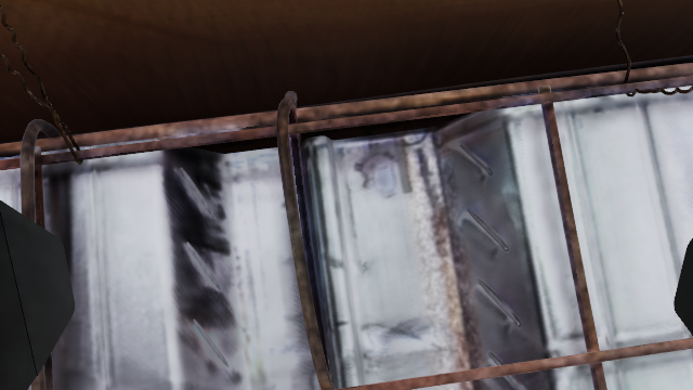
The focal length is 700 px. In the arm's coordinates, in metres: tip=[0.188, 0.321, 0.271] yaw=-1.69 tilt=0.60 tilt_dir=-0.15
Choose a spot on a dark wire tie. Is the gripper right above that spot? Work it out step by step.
Dark wire tie: at (59, 119)
Going straight down, the gripper lands at: (343, 307)
Error right in the image ≈ -0.156 m
Error up in the image ≈ 0.099 m
Image right, in the arm's axes = (cos(yaw), sin(yaw)) = (cos(-1.69), sin(-1.69)) = (-0.119, -0.993)
Image up, in the arm's axes = (-sin(yaw), cos(yaw)) = (0.993, -0.119)
Move = error right × image right + error up × image up = -0.156 × (-0.119, -0.993) + 0.099 × (0.993, -0.119) = (0.117, 0.143) m
Target = tip + move = (0.188, 0.321) + (0.117, 0.143) = (0.305, 0.464) m
Distance to move = √(0.117² + 0.143²) = 0.185 m
Lined up (within 0.02 m)? 0.185 ≥ 0.02, so no
